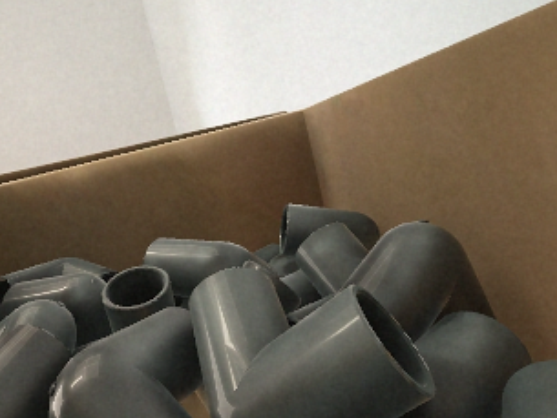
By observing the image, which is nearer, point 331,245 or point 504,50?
point 504,50

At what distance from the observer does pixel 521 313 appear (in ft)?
0.485

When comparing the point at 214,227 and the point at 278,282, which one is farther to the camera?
the point at 214,227

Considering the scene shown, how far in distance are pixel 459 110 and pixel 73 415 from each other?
14.0 cm

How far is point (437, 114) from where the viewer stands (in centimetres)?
16.2

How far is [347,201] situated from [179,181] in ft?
0.320

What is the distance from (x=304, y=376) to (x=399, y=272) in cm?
5.1

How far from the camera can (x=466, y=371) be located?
10.9 centimetres

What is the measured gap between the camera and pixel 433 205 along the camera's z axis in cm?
17.6

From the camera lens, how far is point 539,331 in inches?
5.62

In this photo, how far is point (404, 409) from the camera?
8.8cm

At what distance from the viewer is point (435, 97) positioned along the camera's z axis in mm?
160

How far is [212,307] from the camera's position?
4.43 inches

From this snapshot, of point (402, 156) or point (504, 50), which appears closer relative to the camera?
point (504, 50)

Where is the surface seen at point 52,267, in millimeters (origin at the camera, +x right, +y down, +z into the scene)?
(-117, 30, 215)

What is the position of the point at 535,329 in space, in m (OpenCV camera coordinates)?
(0.074, 0.035, 0.144)

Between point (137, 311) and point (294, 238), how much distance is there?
0.272 ft
